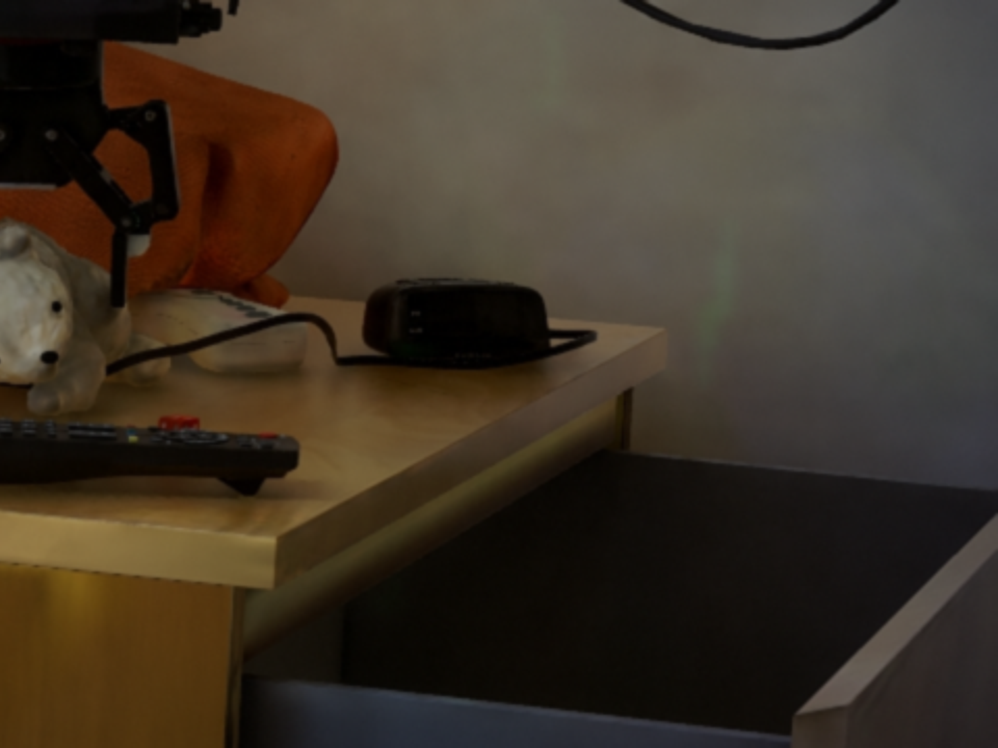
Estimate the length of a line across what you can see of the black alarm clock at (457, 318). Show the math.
True size ≈ 10.2 cm
Endpoints: (364, 318), (546, 318)
Size in pixels = 546 - 364 = 182 px
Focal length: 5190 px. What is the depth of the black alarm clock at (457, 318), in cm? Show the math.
Distance = focal length * true size / size in pixels = 5190 * 10.2 / 182 = 290.9 cm
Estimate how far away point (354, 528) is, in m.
2.376
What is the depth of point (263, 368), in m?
2.751
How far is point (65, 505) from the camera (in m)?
2.304
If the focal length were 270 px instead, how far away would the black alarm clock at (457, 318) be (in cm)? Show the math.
Distance = focal length * true size / size in pixels = 270 * 10.2 / 182 = 15.1 cm
